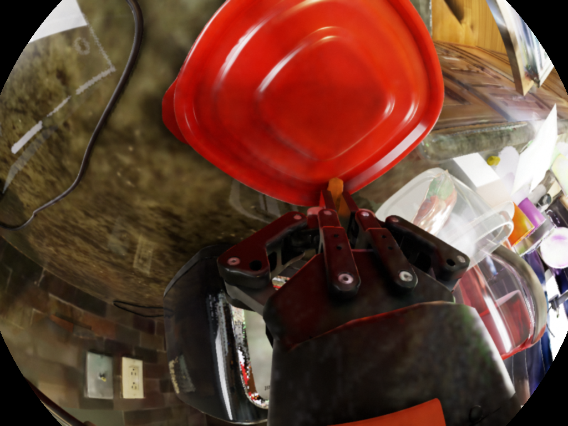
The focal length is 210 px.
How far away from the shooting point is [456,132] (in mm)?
158

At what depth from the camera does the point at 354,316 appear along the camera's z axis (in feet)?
0.209

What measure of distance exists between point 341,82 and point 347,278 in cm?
9.8

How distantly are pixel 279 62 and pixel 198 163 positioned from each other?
0.086m

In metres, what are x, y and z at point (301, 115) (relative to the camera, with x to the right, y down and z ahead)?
(0.010, -0.055, 0.112)

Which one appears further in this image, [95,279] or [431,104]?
[95,279]

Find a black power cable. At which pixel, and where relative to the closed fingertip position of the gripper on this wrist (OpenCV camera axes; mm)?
(86,158), offset (-185, -30, -65)

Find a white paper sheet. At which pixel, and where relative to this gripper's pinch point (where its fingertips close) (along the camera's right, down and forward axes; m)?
(520, 178), offset (0.395, -0.055, 0.041)

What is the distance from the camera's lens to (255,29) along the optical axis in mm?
74

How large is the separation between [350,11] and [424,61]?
0.194 ft

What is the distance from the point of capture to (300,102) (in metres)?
0.105

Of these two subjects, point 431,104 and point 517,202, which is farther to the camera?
point 517,202

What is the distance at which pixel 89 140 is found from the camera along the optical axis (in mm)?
99

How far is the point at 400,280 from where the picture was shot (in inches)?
2.73

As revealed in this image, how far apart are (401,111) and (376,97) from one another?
27 mm

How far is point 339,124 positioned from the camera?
4.67 inches

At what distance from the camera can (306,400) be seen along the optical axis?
3.1 centimetres

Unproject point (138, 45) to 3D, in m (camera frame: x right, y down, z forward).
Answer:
(-0.074, -0.085, 0.065)

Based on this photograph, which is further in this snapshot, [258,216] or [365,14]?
[258,216]
